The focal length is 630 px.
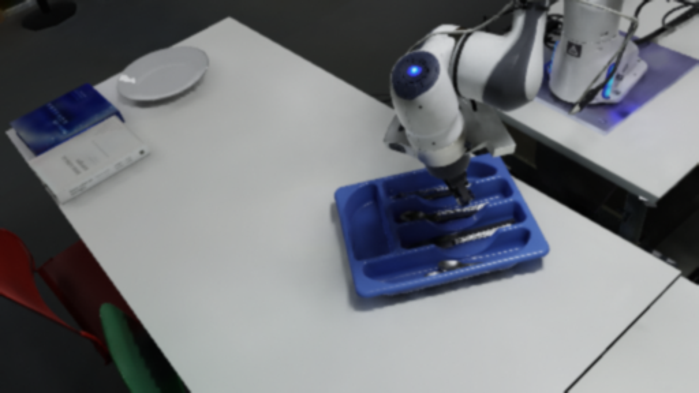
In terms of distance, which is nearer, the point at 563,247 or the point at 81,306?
the point at 563,247

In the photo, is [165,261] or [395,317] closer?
[395,317]

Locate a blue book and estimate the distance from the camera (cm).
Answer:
(79, 104), 169.6 cm

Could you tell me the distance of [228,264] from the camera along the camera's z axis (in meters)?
1.250

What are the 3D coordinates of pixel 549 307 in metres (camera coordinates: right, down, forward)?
(0.339, 0.188, 1.065)

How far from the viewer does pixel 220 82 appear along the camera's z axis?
5.693ft

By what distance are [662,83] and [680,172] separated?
0.266 metres

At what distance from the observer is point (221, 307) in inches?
46.25

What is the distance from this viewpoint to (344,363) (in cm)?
105.0

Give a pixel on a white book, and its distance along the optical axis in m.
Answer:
(62, 171), 1.500 m

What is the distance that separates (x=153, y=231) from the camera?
135.2 cm

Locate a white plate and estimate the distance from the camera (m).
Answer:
(152, 73), 1.820 m

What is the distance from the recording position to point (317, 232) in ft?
4.179

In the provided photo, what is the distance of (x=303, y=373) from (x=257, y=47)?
1.096m

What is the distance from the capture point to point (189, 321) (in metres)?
1.164

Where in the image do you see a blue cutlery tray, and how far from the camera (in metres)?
(362,235), 1.246 metres

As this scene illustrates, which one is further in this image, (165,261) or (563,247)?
(165,261)

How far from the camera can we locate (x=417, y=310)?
1.103m

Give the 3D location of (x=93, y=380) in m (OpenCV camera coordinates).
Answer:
(-0.809, 0.580, 1.989)

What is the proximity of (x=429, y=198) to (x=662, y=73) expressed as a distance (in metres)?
0.618

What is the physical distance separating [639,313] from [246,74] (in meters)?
1.170
